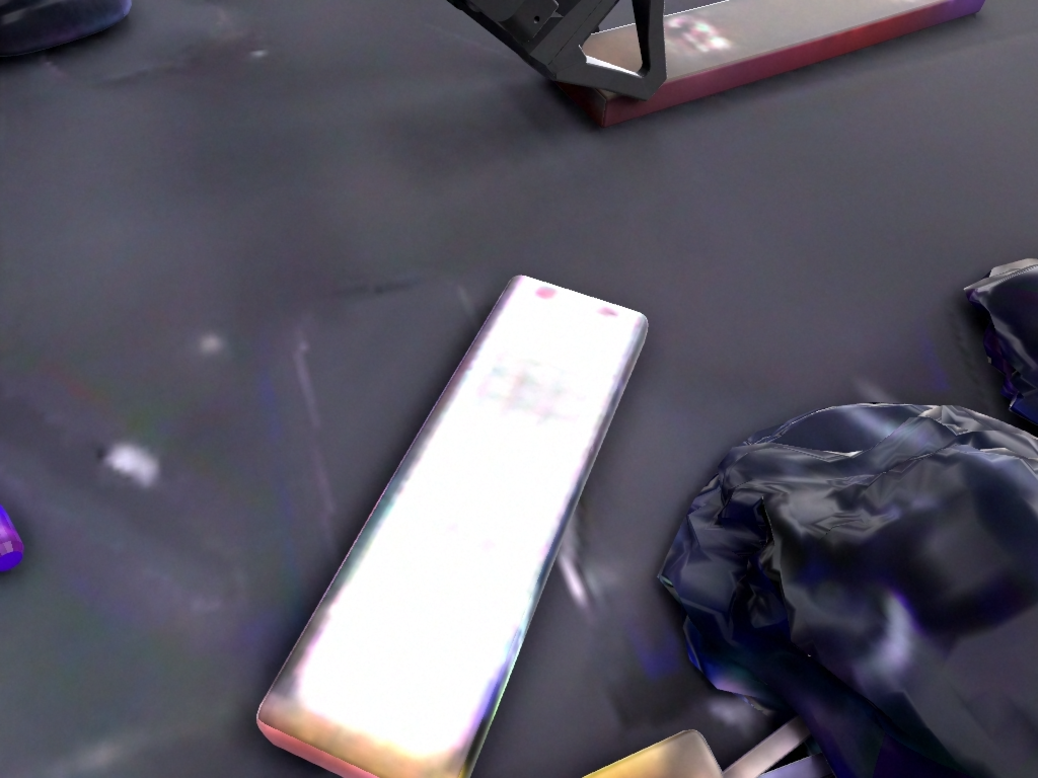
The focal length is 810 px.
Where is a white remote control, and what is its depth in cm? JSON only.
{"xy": [435, 656], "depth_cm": 20.7}
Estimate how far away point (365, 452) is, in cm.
26.7
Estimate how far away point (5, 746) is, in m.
0.209
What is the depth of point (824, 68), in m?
0.422
